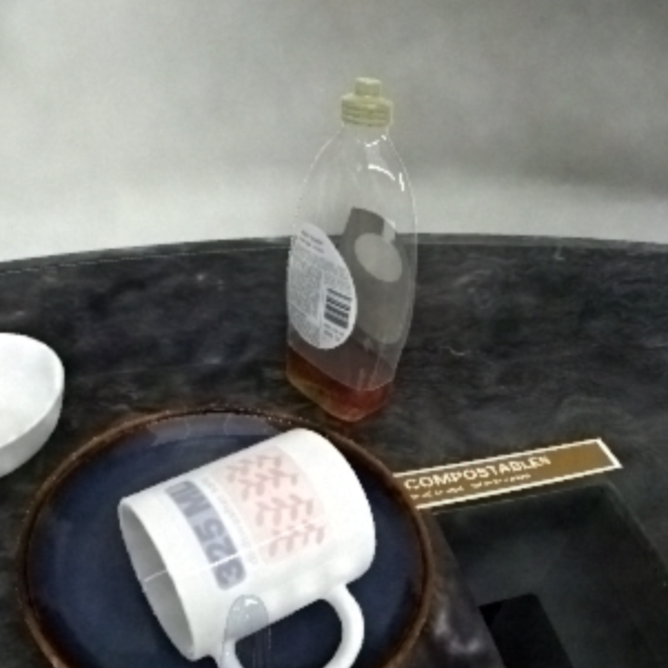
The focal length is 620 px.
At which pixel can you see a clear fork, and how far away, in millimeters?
(254, 633), 133 millimeters

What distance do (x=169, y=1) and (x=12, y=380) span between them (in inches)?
11.24

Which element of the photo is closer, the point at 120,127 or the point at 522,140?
the point at 120,127

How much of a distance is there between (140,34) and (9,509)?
310 millimetres

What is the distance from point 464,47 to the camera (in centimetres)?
42.1

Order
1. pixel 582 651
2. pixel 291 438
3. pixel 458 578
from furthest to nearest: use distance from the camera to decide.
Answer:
1. pixel 582 651
2. pixel 458 578
3. pixel 291 438

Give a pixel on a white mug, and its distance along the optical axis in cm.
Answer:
(278,518), 24.7 cm

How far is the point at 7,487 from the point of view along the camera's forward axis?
0.345 m

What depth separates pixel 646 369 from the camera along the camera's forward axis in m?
0.556

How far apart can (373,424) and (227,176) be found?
0.664ft

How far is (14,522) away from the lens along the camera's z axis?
322mm

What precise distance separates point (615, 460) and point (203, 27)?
41.7 centimetres

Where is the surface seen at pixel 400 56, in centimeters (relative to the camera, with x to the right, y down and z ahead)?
(5.2, -19.6, 41.2)

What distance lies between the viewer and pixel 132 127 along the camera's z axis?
1.256 ft

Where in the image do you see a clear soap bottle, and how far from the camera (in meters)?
[371, 205], 0.356 meters

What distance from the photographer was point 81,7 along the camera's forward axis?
0.330 meters

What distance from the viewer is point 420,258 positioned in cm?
48.5

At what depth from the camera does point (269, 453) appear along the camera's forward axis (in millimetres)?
274

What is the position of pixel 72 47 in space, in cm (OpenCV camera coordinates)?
(-15.5, -18.7, 34.2)
